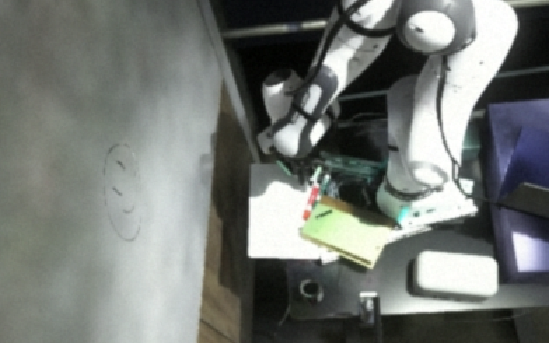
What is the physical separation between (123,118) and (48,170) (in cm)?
28.7

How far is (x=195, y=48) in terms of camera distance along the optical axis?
1.47m

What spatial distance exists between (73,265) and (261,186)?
0.72m

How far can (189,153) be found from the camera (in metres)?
1.35

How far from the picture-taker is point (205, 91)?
60.99 inches

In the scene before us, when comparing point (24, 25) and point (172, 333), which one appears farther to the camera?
point (172, 333)

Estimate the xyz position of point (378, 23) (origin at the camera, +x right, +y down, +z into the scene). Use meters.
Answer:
(0.161, -0.230, 0.785)

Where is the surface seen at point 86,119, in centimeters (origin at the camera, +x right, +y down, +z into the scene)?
(-32.9, -8.7, 79.3)

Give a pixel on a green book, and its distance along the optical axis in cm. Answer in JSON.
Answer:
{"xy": [355, 237], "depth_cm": 123.4}

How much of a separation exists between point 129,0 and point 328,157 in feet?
2.27

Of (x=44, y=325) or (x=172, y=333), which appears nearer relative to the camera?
(x=44, y=325)

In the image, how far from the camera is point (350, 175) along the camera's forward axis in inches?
54.70

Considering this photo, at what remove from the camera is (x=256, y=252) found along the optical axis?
1.27m

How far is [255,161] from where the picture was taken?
2.41 metres

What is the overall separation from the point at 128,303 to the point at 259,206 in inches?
21.22

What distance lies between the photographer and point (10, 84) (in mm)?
610

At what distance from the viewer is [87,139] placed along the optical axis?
79.2cm
